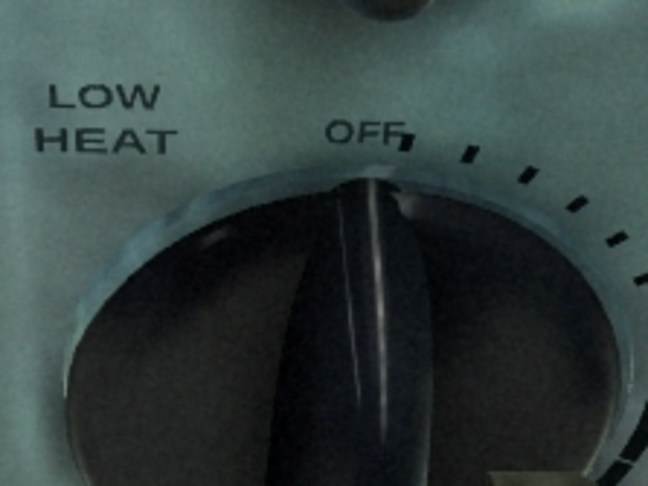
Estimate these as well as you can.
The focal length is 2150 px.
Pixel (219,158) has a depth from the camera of 5.3 inches.
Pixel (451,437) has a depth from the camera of 5.7 inches.
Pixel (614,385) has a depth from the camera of 5.7 inches.
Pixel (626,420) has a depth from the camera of 6.0 inches.
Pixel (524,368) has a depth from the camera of 5.6 inches.
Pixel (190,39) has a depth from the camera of 5.1 inches.
